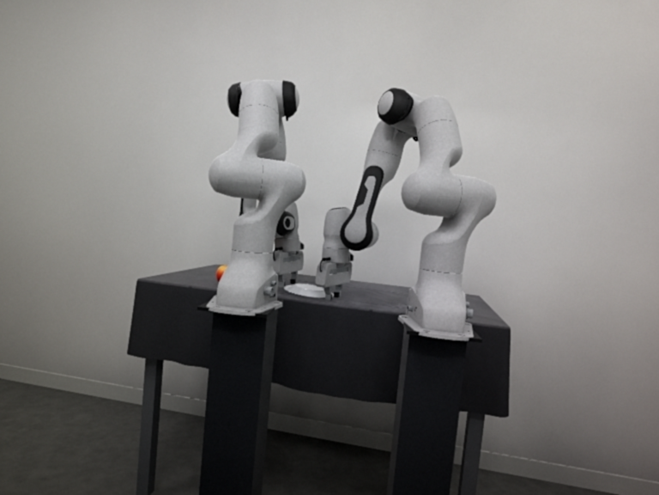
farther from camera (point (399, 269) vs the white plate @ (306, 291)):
point (399, 269)
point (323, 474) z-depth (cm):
178
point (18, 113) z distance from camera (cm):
232
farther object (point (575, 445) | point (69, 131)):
point (69, 131)
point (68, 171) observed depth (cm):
228
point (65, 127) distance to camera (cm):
227
